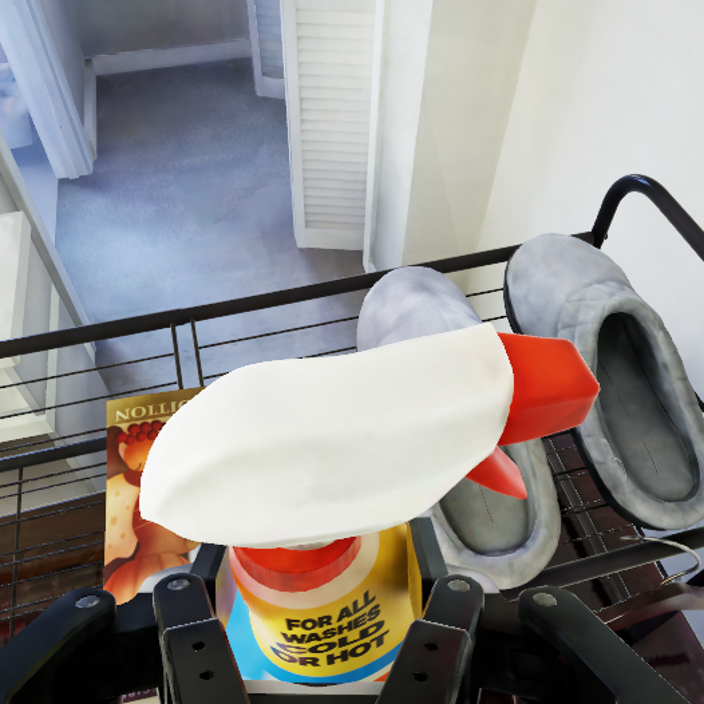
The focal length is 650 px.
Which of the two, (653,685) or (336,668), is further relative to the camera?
(336,668)

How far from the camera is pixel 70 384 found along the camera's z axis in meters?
1.404

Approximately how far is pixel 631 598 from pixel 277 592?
41.4 centimetres

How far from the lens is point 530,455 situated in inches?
16.90

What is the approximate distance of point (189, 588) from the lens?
152mm

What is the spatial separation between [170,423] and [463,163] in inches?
57.23

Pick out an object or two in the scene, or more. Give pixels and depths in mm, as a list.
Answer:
- black shoe rack (27, 343): 536 mm
- grey slipper (636, 473): 453 mm
- wooden clothes hanger (612, 614): 498 mm

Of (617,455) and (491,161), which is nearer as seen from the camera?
(617,455)

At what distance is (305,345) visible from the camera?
6.299ft

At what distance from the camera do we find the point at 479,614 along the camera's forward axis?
0.146 meters

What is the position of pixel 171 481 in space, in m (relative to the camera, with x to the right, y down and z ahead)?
(-0.036, 0.026, 0.129)

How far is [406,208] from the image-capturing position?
1.565 metres

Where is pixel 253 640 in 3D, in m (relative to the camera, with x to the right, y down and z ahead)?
(-0.031, 0.091, 0.209)

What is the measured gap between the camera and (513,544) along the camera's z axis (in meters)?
0.417

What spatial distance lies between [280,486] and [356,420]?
0.019 metres

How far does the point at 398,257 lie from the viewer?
172.4cm

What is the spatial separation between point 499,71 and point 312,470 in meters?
1.367

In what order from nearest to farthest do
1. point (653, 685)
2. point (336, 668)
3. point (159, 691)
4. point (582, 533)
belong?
1. point (653, 685)
2. point (159, 691)
3. point (336, 668)
4. point (582, 533)
